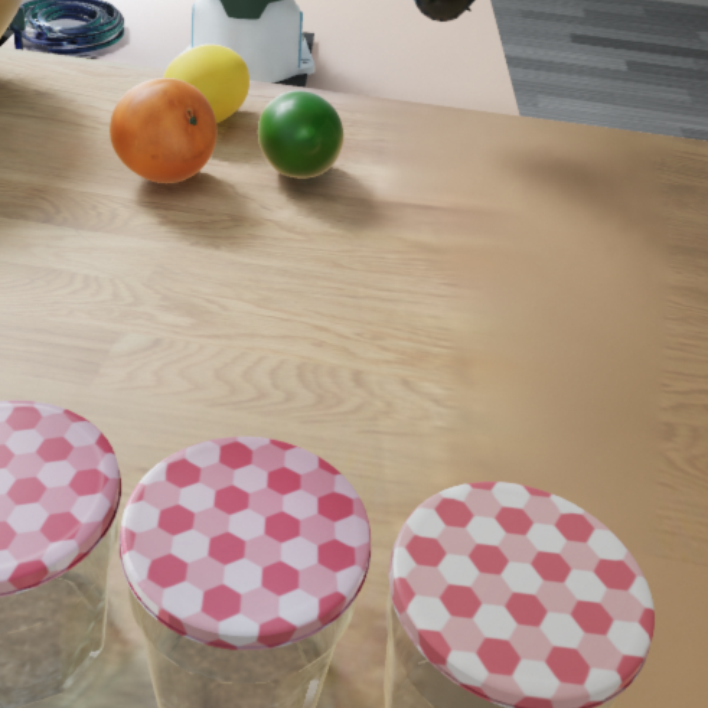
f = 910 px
camera depth of the dark plum at (x=454, y=6) (m)	0.74
3D distance between the green lemon at (x=315, y=143) and the dark plum at (x=454, y=6) (m)	0.19
distance from camera to the orange fruit at (x=156, y=127) (m)	0.62
Euclidean the spot at pixel (x=251, y=20)–the orange fruit at (x=156, y=127) (m)	0.57
the green lemon at (x=315, y=143) distance to camera (m)	0.66
depth at the spot at pixel (x=467, y=648) (m)	0.30
the spot at pixel (x=251, y=20) range from camera (m)	1.13
